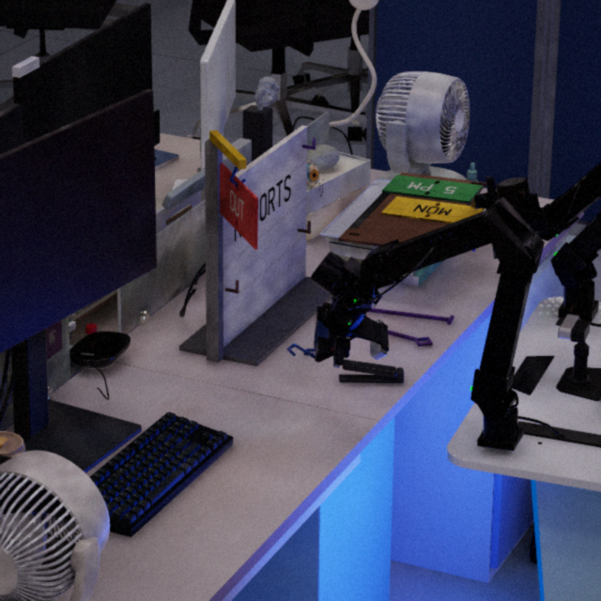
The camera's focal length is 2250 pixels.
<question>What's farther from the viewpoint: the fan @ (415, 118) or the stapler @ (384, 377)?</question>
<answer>The fan.</answer>
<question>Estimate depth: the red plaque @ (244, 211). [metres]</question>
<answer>3.96 metres.</answer>
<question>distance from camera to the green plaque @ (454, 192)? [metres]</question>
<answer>4.73 metres.</answer>
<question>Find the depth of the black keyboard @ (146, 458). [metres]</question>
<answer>3.83 metres.</answer>
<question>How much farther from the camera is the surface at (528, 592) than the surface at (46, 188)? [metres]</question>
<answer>1.24 metres.</answer>
